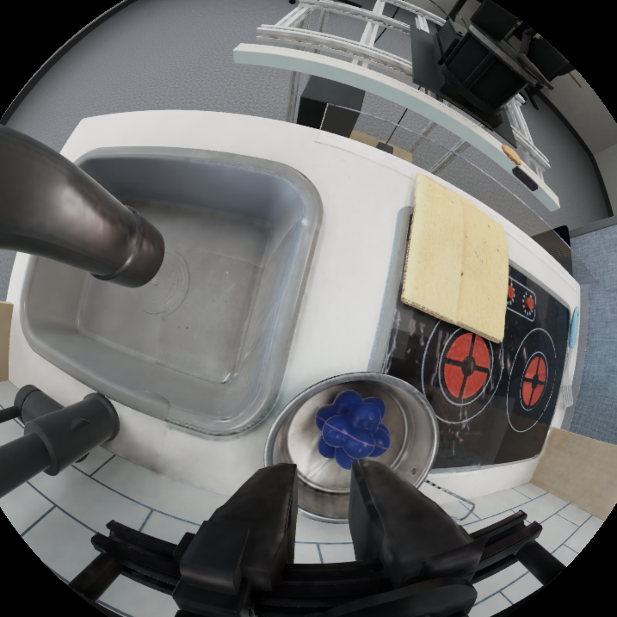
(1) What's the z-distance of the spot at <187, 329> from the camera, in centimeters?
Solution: Roughly 19.8 centimeters
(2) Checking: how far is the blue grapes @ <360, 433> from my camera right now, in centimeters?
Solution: Roughly 11.2 centimeters
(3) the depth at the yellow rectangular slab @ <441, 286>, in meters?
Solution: Roughly 0.152 meters
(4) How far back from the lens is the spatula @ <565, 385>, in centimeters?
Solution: Roughly 18.2 centimeters
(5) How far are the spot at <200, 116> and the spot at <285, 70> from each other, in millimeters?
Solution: Roughly 1274 millimeters
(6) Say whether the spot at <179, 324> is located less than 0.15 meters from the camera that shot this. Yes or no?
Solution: No
